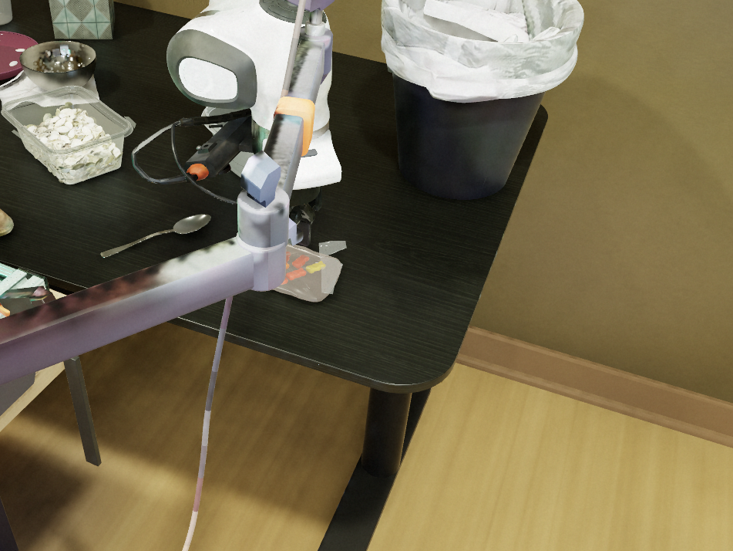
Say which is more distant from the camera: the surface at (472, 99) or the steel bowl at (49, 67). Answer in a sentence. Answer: In terms of distance to the camera, between the surface at (472, 99) and the steel bowl at (49, 67) the larger belongs to the steel bowl at (49, 67).
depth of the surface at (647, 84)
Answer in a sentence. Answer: The picture puts the surface at (647, 84) at a depth of 1.43 meters.
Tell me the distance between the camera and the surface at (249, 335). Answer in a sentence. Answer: From where the picture was taken, the surface at (249, 335) is about 0.97 meters away.
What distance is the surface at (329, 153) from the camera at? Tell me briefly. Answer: The camera depth at the surface at (329, 153) is 0.90 meters.
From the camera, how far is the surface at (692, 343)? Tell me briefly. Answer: The camera depth at the surface at (692, 343) is 1.72 meters.
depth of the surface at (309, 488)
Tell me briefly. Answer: The camera depth at the surface at (309, 488) is 1.64 meters.
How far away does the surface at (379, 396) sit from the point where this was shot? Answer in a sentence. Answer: Measured from the camera, the surface at (379, 396) is 1.50 meters away.
